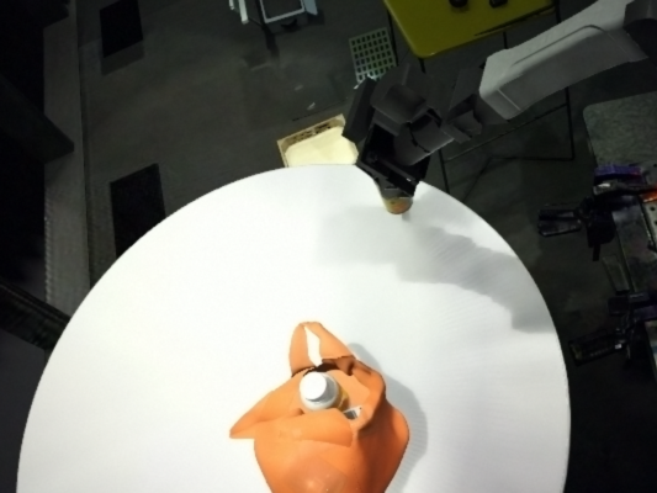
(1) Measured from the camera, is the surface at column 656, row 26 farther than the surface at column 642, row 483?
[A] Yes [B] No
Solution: B
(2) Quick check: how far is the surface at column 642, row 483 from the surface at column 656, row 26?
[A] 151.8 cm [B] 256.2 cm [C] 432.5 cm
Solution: A
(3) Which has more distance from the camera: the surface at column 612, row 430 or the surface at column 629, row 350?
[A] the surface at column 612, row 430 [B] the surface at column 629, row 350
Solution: A
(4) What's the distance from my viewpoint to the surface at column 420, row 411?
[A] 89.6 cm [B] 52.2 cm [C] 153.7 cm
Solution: A
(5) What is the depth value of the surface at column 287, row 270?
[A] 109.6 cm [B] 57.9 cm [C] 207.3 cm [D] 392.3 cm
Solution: A
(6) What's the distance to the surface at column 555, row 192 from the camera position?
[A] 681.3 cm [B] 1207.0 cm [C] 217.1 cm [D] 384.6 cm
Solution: C
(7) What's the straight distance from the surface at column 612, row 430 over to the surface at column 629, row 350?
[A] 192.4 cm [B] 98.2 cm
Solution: B
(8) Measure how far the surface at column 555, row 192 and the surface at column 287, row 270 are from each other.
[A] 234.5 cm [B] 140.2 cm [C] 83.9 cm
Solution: B
